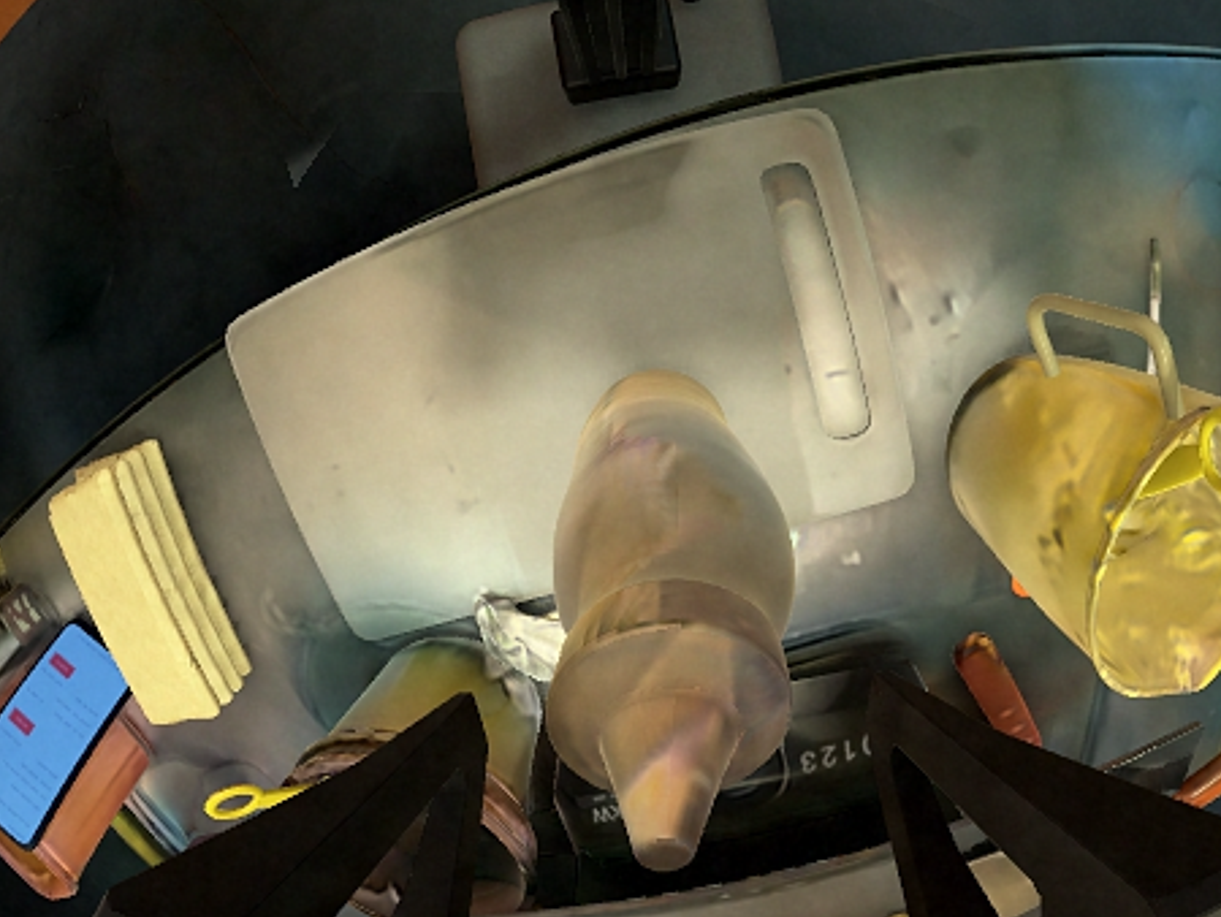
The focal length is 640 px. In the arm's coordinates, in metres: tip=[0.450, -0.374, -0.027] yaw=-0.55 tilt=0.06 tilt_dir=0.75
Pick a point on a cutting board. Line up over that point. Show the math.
Cutting board: at (449, 478)
Going straight down, the gripper lands at: (672, 682)
Offset right in the picture ≈ -0.105 m
Offset up in the picture ≈ -0.014 m, ignoring height (the point only appears above the landing spot because of the viewpoint)
Picture right, in the arm's axes = (cos(yaw), sin(yaw)) = (cos(-0.55), sin(-0.55)) = (0.853, -0.523)
Picture up, in the arm's axes = (-sin(yaw), cos(yaw)) = (0.523, 0.853)
Move = offset right * picture right + offset up * picture up = -0.105 * (0.853, -0.523) + (-0.014) * (0.523, 0.853) = (-0.097, 0.043) m
Target = tip + move = (0.450, -0.374) + (-0.097, 0.043) = (0.353, -0.331) m
Distance to move = sqrt((-0.097)^2 + 0.043^2) = 0.106 m
Lined up before the move (within 0.02 m)? 0.106 >= 0.02, so no
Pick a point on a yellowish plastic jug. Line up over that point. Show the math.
Yellowish plastic jug: at (1176, 568)
Going straight down, the gripper lands at: (672, 682)
Offset right in the picture ≈ 0.260 m
Offset up in the picture ≈ -0.054 m, ignoring height (the point only appears above the landing spot because of the viewpoint)
Picture right, in the arm's axes = (cos(yaw), sin(yaw)) = (cos(-0.55), sin(-0.55)) = (0.853, -0.523)
Picture up, in the arm's axes = (-sin(yaw), cos(yaw)) = (0.523, 0.853)
Move = offset right * picture right + offset up * picture up = 0.260 * (0.853, -0.523) + (-0.054) * (0.523, 0.853) = (0.194, -0.182) m
Target = tip + move = (0.450, -0.374) + (0.194, -0.182) = (0.644, -0.556) m
Distance to move = sqrt(0.194^2 + (-0.182)^2) = 0.266 m
Lined up before the move (within 0.02 m)? 0.266 >= 0.02, so no
